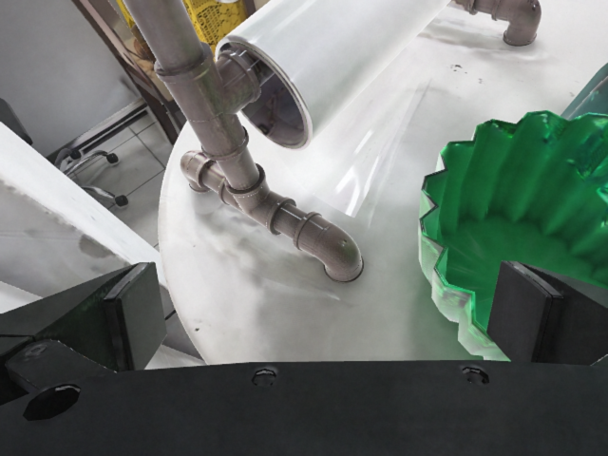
distance from camera to the brown pipe stand @ <217, 165> - 0.30 metres
sensor-to-surface at <464, 146> distance - 0.19 metres
the surface at <517, 288> camera distance - 0.10 metres
measured depth of the surface at <238, 180> - 0.25 metres
farther from viewpoint the surface at <345, 39> vs the surface at <293, 112> - The surface at <293, 112>
range to the surface at <300, 104> - 0.21 metres
d(the brown pipe stand @ <217, 165>, the surface at <345, 39>) - 0.16 metres
